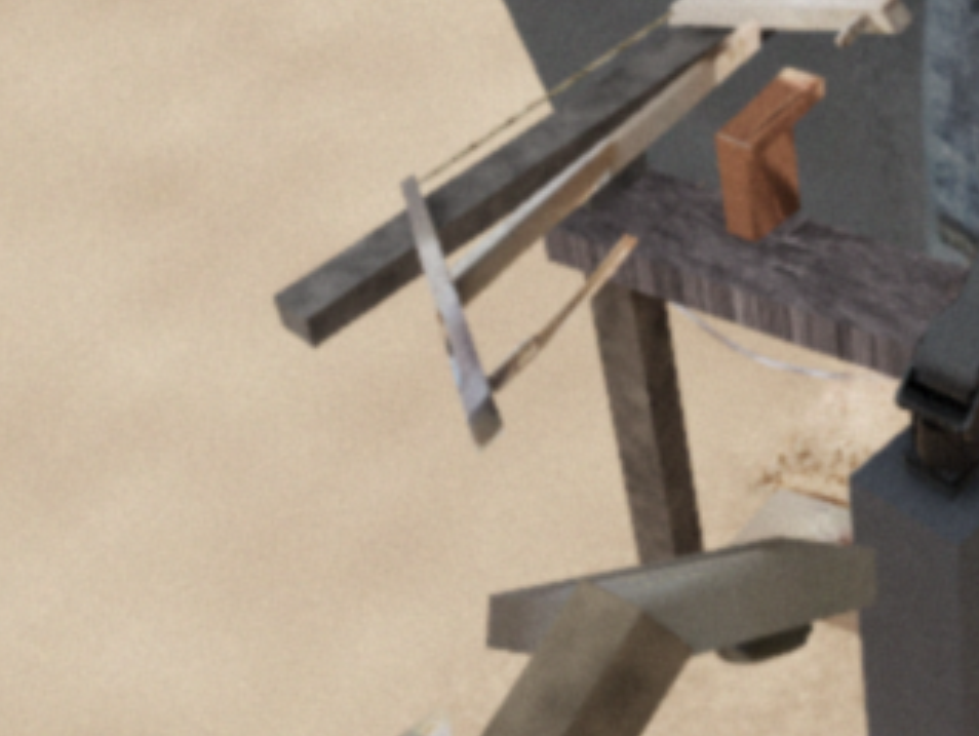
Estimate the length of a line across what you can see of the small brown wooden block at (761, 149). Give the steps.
Actual size: about 19.7 cm
Opposite edges: (743, 236), (777, 77)
Size in the image = sqrt((777 - 743)^2 + (236 - 77)^2) = 163 px
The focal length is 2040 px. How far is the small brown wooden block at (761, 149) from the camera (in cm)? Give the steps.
Depth = focal length * actual size / size in the image = 2040 * 19.7 / 163 = 246.6 cm
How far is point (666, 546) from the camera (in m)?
2.949
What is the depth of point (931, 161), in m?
3.238
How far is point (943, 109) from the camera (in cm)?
307.6
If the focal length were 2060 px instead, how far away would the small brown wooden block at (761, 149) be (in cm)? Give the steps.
Depth = focal length * actual size / size in the image = 2060 * 19.7 / 163 = 249.0 cm
